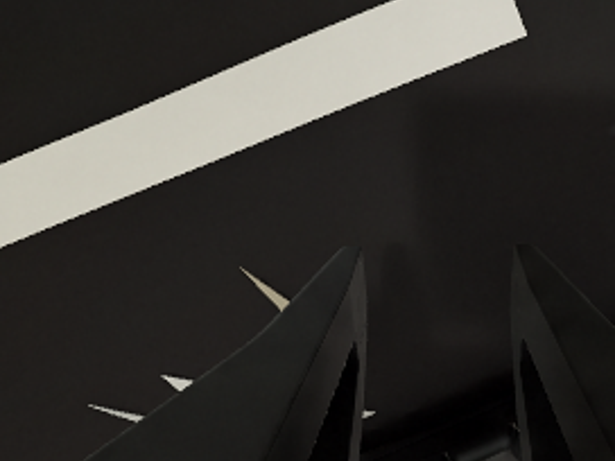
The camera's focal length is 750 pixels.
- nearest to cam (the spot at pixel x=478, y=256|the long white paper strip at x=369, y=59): The long white paper strip at x=369, y=59.
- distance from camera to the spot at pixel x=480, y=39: 12cm.
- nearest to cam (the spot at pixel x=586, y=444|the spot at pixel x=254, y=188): The spot at pixel x=586, y=444.
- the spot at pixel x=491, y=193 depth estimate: 14cm.
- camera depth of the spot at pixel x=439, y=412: 18cm.
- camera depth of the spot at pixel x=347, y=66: 13cm.
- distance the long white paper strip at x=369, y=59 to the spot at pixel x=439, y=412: 10cm.
